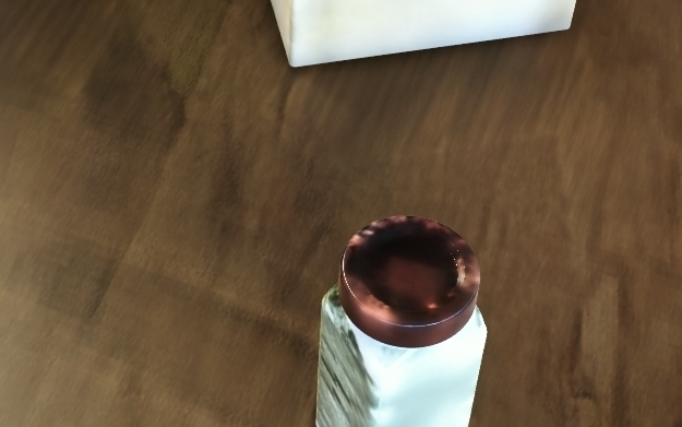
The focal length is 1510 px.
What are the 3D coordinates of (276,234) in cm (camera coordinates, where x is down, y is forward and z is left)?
(0.8, 61.7, 2.6)

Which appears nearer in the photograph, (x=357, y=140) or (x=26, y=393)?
(x=26, y=393)

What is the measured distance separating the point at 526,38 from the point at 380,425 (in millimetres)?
257

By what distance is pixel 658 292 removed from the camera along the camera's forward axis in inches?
23.85

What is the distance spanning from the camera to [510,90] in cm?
67.3

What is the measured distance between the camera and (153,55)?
2.227 ft

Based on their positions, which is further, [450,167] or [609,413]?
[450,167]

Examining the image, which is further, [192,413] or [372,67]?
[372,67]

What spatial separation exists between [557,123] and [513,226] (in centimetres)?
6.2

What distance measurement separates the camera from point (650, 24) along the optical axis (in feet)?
2.305

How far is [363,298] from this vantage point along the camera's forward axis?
0.465 metres

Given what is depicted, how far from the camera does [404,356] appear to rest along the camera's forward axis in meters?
0.475

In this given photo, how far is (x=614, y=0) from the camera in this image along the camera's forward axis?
712 millimetres

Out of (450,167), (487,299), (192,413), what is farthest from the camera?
(450,167)

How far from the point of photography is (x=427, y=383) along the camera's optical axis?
49.1 cm

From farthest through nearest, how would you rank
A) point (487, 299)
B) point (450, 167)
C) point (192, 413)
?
1. point (450, 167)
2. point (487, 299)
3. point (192, 413)

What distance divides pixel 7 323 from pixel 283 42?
0.187 metres

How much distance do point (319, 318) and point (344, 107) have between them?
11.3cm

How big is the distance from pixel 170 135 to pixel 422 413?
0.202 m

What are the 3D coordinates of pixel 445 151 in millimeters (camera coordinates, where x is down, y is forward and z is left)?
(-27, 649, -45)

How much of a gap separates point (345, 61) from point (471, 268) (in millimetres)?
226

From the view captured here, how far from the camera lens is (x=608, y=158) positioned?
64.9 cm

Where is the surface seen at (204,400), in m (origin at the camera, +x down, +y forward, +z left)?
(0.070, 0.566, 0.051)
